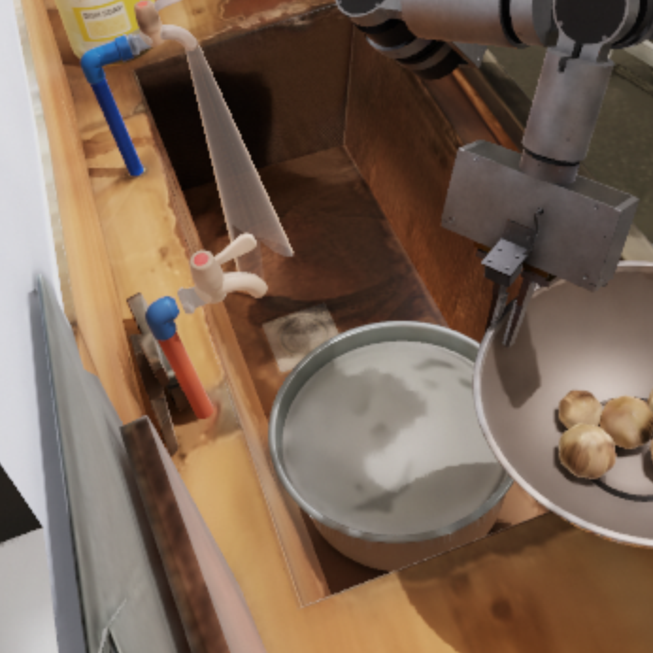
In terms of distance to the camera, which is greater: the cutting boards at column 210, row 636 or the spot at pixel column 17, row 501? The cutting boards at column 210, row 636.
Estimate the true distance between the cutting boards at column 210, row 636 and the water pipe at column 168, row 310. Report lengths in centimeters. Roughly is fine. About 38 cm.
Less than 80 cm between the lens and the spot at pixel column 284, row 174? No.
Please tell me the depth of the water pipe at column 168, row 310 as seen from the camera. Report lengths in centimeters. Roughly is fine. About 93 cm.
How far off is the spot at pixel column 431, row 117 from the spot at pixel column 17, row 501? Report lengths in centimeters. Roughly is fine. About 102 cm.
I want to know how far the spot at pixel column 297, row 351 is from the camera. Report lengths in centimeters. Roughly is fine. About 140 cm.
